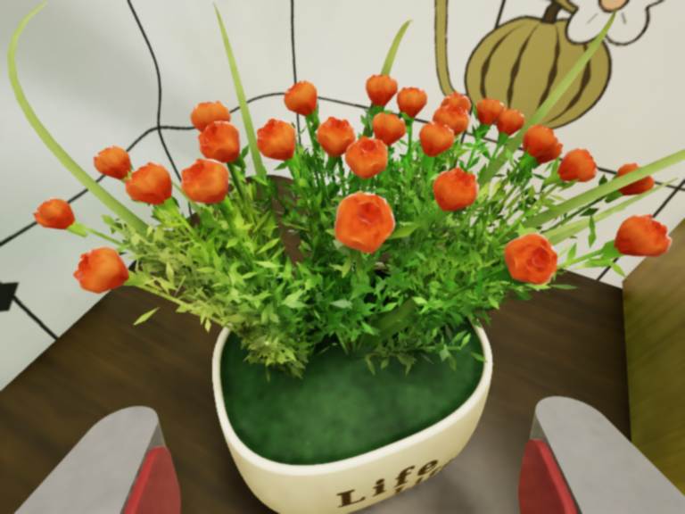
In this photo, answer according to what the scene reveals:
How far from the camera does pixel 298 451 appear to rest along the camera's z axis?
12.6 cm

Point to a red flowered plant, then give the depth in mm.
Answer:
[349, 434], 129 mm

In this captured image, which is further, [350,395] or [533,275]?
[350,395]

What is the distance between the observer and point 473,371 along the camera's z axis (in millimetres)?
146

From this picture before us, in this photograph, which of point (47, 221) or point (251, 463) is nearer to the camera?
point (47, 221)

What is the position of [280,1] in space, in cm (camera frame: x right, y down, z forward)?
(-3.8, -15.5, 22.5)

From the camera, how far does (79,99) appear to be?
0.17 m

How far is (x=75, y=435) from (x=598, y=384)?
27.6 centimetres

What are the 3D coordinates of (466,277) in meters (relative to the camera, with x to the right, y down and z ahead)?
(0.038, 0.006, 0.115)

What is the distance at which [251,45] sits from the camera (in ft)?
0.80

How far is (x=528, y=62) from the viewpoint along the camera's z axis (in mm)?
196

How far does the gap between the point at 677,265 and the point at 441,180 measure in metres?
0.21

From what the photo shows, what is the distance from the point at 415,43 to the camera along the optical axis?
214 mm

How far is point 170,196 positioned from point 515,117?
107 mm

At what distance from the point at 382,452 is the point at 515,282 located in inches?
2.97

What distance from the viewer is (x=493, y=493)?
0.17m

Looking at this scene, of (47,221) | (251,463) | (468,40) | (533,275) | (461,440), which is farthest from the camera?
(468,40)

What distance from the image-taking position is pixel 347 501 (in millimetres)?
133
